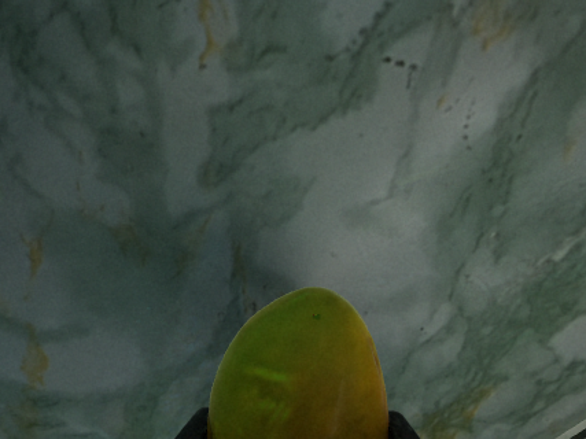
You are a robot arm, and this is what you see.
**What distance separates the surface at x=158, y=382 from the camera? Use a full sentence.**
Seen from the camera, the surface at x=158, y=382 lies at a depth of 14.9 centimetres.

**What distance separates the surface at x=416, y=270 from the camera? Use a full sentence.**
Seen from the camera, the surface at x=416, y=270 lies at a depth of 13.0 centimetres.

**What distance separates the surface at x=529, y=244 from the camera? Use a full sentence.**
Seen from the camera, the surface at x=529, y=244 lies at a depth of 12.7 centimetres.

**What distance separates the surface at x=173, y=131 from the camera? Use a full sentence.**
Seen from the camera, the surface at x=173, y=131 lies at a depth of 10.6 centimetres.

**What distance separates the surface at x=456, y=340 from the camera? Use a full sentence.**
Seen from the camera, the surface at x=456, y=340 lies at a depth of 14.6 centimetres.

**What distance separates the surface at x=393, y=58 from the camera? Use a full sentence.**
Seen from the camera, the surface at x=393, y=58 lies at a depth of 10.0 centimetres.

